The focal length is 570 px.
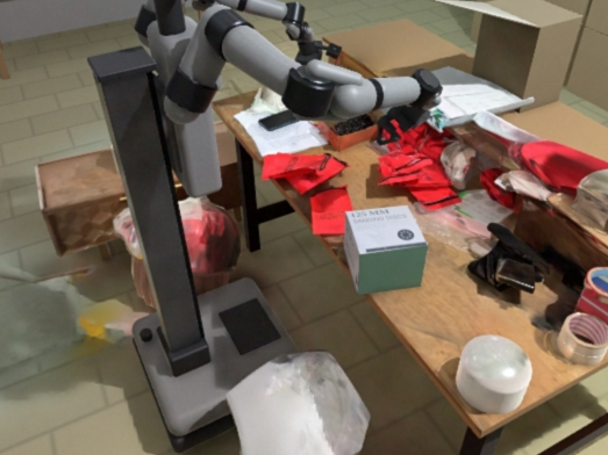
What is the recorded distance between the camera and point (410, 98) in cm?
112.1

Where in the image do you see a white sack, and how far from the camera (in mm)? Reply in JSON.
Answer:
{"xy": [314, 413], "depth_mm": 1518}

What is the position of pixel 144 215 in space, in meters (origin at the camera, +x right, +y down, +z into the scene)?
(-0.402, -0.031, 1.427)

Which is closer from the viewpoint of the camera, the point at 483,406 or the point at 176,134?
the point at 483,406

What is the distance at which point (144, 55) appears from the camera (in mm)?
1231

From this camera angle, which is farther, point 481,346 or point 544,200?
point 544,200

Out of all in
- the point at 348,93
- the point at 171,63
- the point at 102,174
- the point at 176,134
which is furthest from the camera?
the point at 102,174

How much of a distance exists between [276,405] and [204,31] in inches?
37.68

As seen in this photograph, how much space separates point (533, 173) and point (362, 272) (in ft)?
1.63

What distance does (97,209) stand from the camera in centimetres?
221.6

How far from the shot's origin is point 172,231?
1.50 metres

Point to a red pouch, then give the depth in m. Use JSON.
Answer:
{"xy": [336, 199], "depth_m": 1.577}

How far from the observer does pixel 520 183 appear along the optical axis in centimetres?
138.6

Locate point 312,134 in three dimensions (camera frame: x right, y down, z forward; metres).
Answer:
(0.027, -0.314, 1.894)

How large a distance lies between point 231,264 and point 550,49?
1.27 metres

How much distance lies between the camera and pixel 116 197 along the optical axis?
222.2 cm

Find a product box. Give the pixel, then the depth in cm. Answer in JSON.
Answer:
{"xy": [393, 233], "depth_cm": 132.1}

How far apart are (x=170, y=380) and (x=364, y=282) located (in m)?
0.82

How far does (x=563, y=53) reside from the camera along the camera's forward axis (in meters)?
1.61

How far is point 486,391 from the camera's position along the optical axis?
108.8cm
